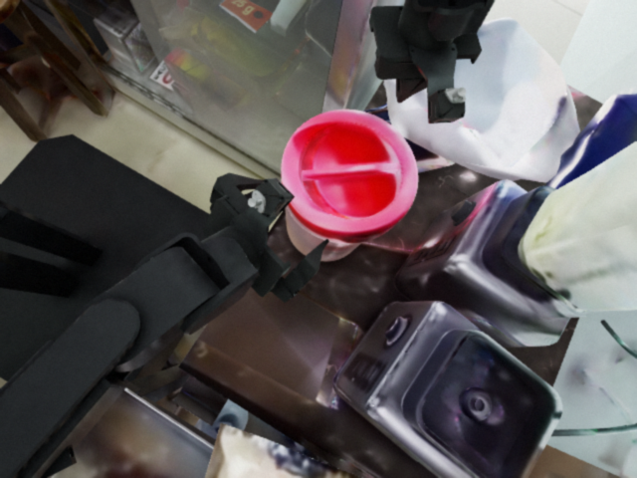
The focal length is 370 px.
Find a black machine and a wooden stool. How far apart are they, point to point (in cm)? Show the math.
Black machine: pixel (471, 419), depth ≈ 40.6 cm
Wooden stool: pixel (51, 46), depth ≈ 122.2 cm
Gap in the image plane ≈ 134.3 cm
Depth gap = 122.2 - 40.6 = 81.6 cm
Total distance = sqrt(gap in the image plane^2 + depth gap^2) = sqrt(134.3^2 + 81.6^2) = 157.1 cm
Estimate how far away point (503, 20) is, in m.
0.530
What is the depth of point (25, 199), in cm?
100.3
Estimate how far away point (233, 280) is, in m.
0.337
